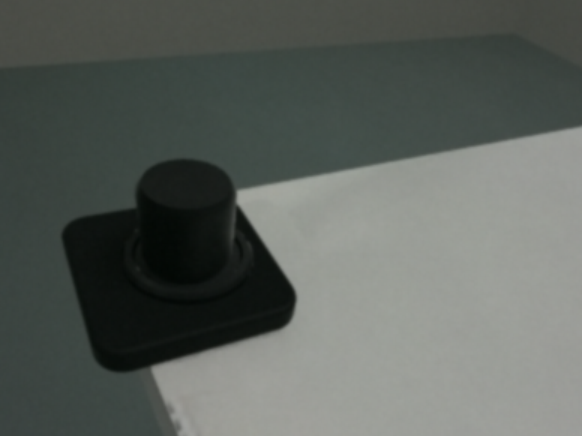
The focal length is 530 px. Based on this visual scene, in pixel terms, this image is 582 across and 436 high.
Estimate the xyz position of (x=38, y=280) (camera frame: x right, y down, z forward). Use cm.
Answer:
(-59.2, 14.8, 122.0)

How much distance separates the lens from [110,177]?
5.224 ft

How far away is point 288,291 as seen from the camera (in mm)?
194

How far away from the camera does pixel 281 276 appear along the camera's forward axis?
20.0 cm

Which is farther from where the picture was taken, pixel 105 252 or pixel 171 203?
pixel 105 252

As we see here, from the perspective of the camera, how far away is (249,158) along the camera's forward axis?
178.2cm

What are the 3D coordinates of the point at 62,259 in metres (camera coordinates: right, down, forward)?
(-0.563, 0.105, 1.286)

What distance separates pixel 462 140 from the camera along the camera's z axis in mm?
2087

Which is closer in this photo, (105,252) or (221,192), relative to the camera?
(221,192)

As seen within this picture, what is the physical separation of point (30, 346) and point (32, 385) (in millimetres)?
100

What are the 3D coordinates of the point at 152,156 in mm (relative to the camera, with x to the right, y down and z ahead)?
(-448, -189, 1715)

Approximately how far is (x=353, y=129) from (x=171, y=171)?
6.242ft

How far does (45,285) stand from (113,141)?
678mm

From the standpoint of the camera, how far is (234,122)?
197.1cm

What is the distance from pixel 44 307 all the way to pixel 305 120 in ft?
3.976

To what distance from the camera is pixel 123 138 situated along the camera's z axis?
1781 millimetres

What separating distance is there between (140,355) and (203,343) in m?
0.021

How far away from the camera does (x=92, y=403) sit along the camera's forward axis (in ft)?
3.214

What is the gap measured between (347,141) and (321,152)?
13.6 centimetres

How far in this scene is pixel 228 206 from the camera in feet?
0.578
